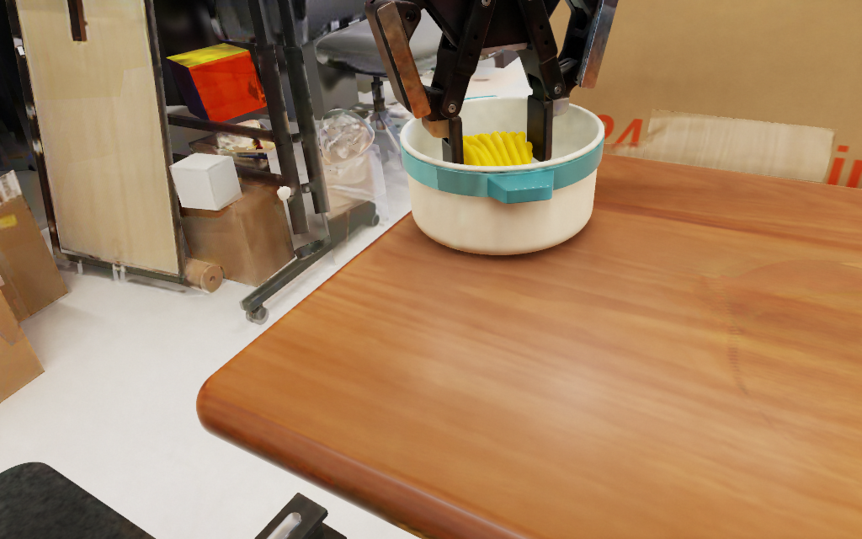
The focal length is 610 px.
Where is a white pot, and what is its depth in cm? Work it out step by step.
Pixel: (536, 221)
Edges: (409, 190), (595, 174)
Size in the image = √((595 − 409)² + (190 − 174)²) = 187 px
Physical size ≈ 11.1 cm
Distance from the camera = focal length × physical size ÷ size in the image = 610 × 11.1 ÷ 187 = 36.2 cm
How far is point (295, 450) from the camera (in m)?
0.25
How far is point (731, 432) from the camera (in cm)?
24.1
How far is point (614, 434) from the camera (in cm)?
24.4
